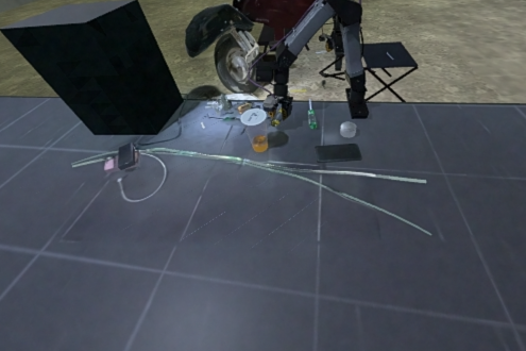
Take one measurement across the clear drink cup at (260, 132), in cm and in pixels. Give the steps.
Physical size ~ 15.5 cm
Edges: (250, 109), (267, 147)
Size in pixels = sqrt((267 - 250)**2 + (147 - 109)**2) = 42 px
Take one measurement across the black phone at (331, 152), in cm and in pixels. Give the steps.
Physical size ~ 15.7 cm
Edges: (315, 154), (360, 151)
Size in pixels = sqrt((360 - 315)**2 + (154 - 151)**2) = 45 px
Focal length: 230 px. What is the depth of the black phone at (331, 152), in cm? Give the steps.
Distance = focal length * physical size / size in pixels = 230 * 15.7 / 45 = 80.2 cm
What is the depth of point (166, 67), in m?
1.016
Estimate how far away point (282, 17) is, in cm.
136.3
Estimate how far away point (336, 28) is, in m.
1.362
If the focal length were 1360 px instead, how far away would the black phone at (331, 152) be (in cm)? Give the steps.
Distance = focal length * physical size / size in pixels = 1360 * 15.7 / 45 = 474.5 cm
